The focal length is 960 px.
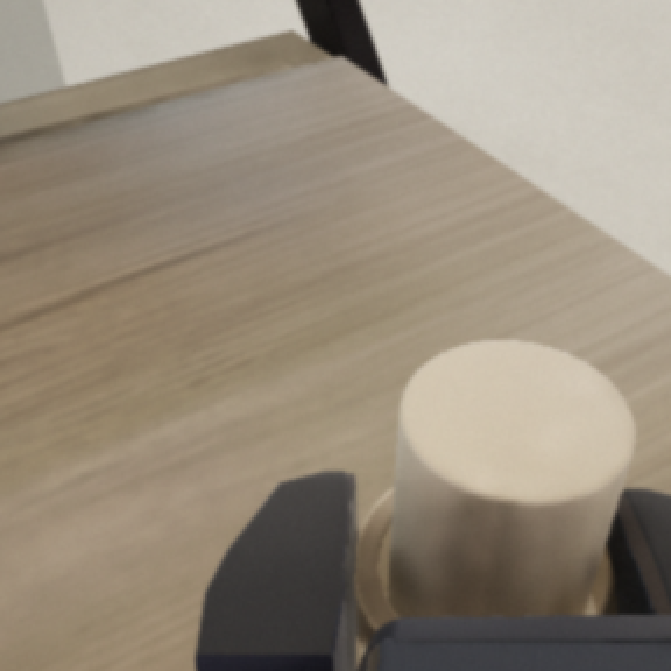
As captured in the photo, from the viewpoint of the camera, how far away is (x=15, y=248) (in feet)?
1.05

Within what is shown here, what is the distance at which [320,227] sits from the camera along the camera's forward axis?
32.1 centimetres

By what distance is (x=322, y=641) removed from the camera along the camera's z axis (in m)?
0.10

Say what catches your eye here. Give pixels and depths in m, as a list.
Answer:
- tall wooden cylinder [469, 509]: 0.109 m

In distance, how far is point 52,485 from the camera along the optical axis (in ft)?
0.78

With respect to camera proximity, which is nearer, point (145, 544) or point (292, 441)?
point (145, 544)

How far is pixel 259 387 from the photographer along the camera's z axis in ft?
0.86

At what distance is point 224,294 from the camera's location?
295 millimetres

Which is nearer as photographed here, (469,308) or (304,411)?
(304,411)

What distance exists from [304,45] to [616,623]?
1.322 ft

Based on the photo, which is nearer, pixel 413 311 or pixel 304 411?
pixel 304 411

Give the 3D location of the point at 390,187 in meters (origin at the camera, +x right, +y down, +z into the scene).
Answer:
(0.020, -0.051, 0.338)

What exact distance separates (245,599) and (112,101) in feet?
1.10

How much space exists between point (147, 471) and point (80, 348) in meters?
0.06

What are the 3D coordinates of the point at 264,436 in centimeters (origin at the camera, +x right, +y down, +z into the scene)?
(-1.8, 2.6, 24.7)

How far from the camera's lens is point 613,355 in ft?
0.86

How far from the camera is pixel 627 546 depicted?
120 mm

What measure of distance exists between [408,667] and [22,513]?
0.601 feet
